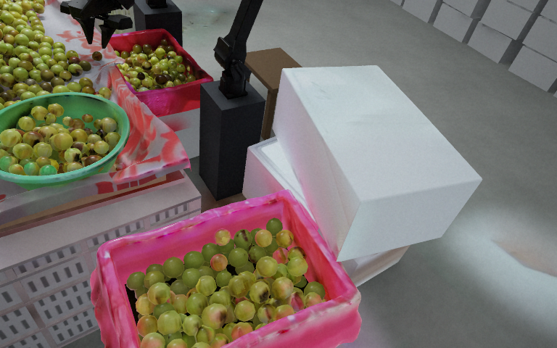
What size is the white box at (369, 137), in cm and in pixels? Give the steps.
Physical span ≈ 44.3 cm
Edges: (335, 66), (419, 242)
Span in the image = √((419 − 335)² + (242 − 66)²) = 195 px
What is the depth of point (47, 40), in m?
1.126
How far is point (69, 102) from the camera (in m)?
0.863
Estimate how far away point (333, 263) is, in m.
0.752
